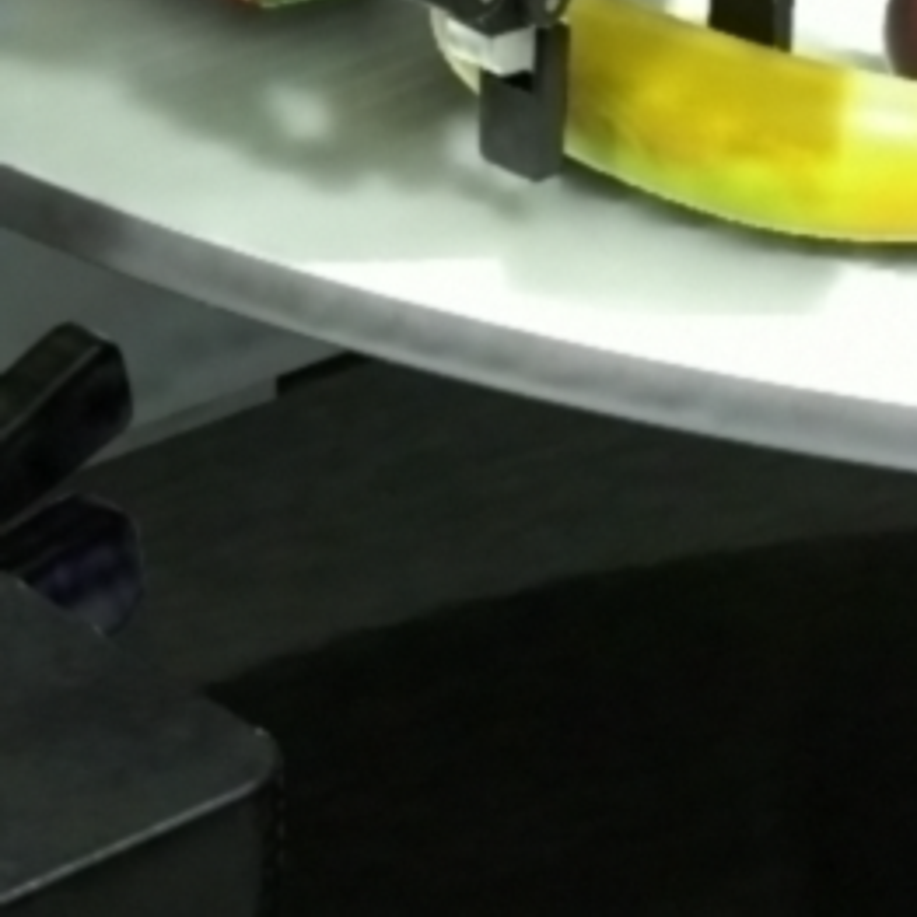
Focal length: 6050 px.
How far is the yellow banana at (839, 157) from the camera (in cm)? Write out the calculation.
Real size ≈ 3.7 cm
Endpoints: (819, 237), (863, 70)
Size in pixels = sqrt((863 - 819)^2 + (237 - 70)^2) = 173 px
Distance from the camera = focal length * real size / size in pixels = 6050 * 3.7 / 173 = 129.4 cm
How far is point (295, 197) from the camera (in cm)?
133.2
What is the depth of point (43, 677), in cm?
110.1
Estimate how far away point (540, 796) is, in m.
2.560
